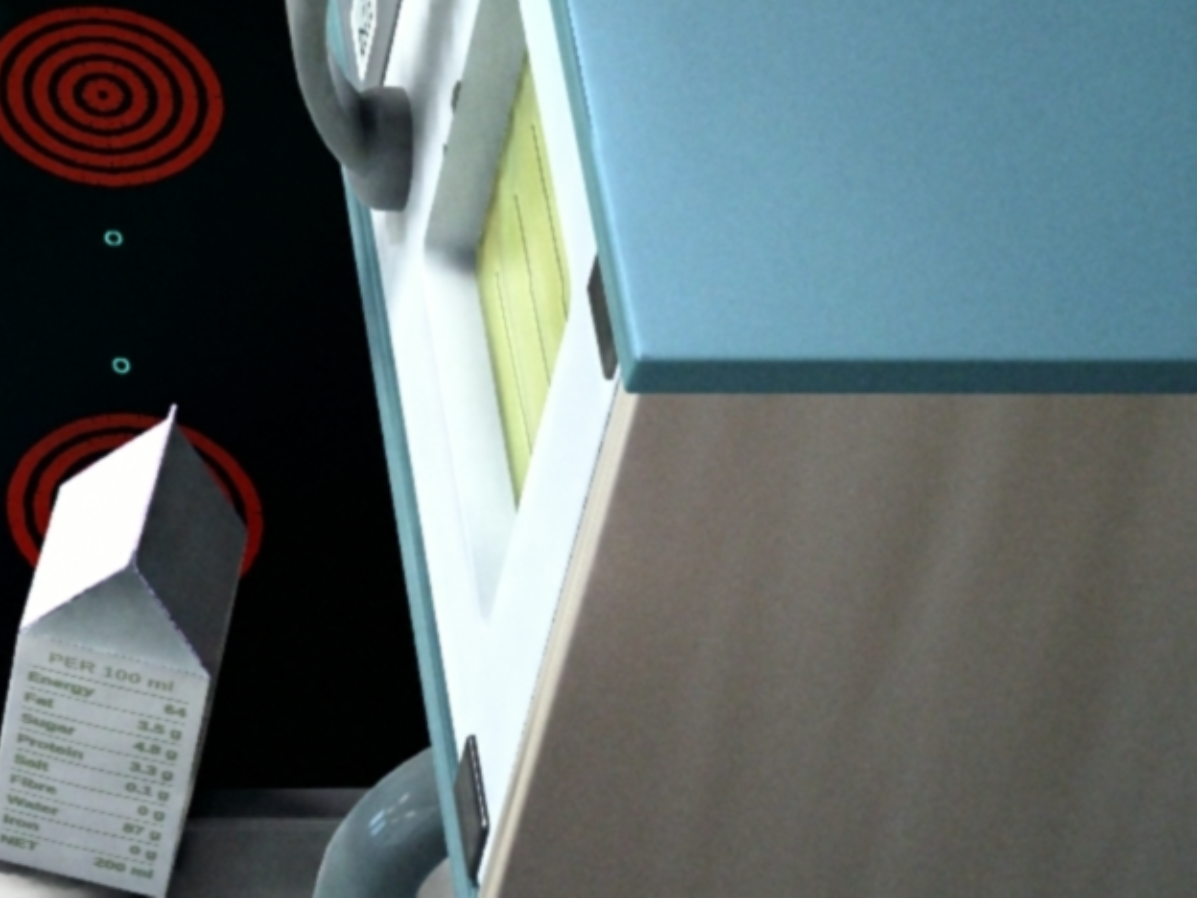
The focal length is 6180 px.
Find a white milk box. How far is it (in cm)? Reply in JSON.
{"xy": [96, 662], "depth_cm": 116.0}
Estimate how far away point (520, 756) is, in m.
0.87
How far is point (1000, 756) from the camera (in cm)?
87.5
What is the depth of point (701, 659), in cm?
85.0
